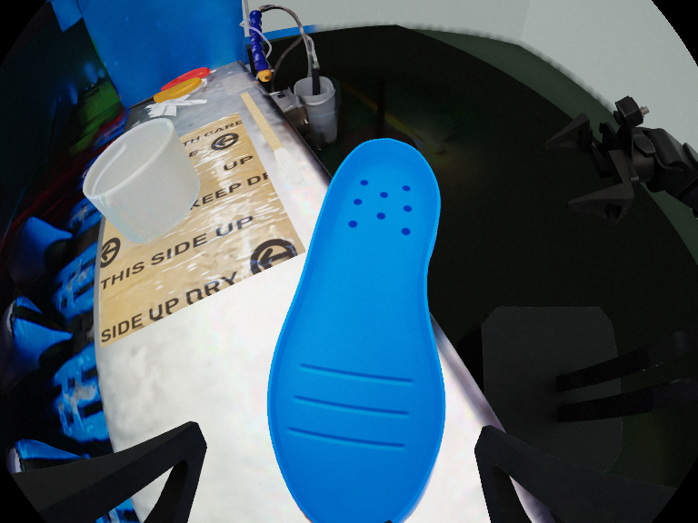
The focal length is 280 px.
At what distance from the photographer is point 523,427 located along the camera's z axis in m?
0.557

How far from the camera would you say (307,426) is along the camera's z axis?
0.387ft

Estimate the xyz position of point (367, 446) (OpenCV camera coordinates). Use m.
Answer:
(0.009, 0.089, 0.112)

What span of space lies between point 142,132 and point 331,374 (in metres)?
0.256

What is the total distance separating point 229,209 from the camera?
0.199 m

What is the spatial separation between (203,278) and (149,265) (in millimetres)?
57

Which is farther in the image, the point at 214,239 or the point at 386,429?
the point at 214,239

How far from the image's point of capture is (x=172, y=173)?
0.555 ft

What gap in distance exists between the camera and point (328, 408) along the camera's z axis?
0.123 meters

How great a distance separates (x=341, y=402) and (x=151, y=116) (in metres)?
0.459

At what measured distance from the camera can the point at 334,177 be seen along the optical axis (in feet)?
0.546

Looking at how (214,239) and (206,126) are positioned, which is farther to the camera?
(206,126)

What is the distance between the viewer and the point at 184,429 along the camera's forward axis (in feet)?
0.218

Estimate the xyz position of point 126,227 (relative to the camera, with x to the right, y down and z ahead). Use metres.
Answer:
(-0.174, -0.027, 0.166)

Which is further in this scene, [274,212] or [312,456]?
[274,212]

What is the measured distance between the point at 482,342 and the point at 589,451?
22.42 inches

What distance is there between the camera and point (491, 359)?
26.18 inches
